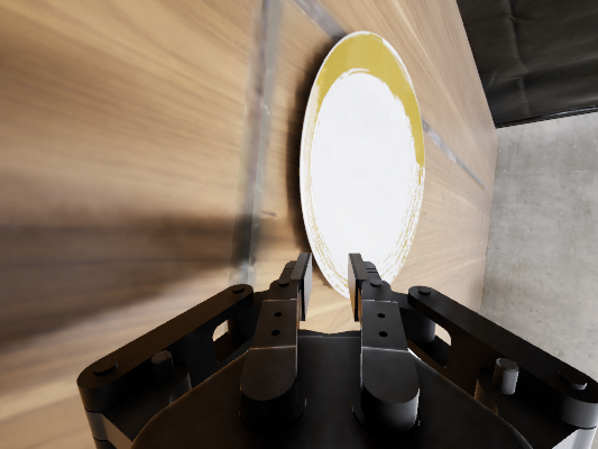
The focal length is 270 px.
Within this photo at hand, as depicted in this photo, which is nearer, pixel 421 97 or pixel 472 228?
pixel 421 97

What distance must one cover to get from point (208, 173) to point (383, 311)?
12.0 centimetres

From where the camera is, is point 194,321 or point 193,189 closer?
point 194,321

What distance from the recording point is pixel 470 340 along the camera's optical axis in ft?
0.261

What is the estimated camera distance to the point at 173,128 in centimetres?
14.1

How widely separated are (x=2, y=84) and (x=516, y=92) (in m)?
1.106

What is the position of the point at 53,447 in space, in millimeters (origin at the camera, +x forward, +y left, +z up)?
(118, 100, -91)

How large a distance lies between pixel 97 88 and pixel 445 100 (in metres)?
0.542

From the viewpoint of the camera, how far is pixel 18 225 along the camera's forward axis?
0.346 ft

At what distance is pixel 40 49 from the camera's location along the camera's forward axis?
10.6cm

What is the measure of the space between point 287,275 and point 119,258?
7.7cm

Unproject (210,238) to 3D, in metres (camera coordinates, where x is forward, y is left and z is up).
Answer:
(0.161, 0.051, -0.008)

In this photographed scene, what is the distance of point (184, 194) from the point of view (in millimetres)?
148

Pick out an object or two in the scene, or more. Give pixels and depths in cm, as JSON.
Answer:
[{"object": "white plate", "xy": [374, 144], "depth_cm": 28.9}]

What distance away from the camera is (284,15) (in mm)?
187

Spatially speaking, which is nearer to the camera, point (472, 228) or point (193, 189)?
point (193, 189)

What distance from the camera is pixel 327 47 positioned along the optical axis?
22.2 cm

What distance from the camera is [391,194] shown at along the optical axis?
0.332m
